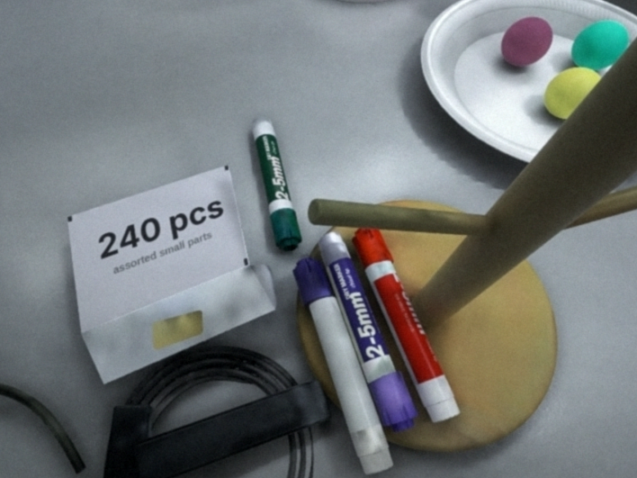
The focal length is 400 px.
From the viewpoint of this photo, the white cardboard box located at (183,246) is 25.4 centimetres away.
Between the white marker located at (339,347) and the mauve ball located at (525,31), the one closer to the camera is the white marker.
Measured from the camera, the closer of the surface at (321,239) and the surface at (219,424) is the surface at (219,424).
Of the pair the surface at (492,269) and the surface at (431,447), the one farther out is the surface at (431,447).
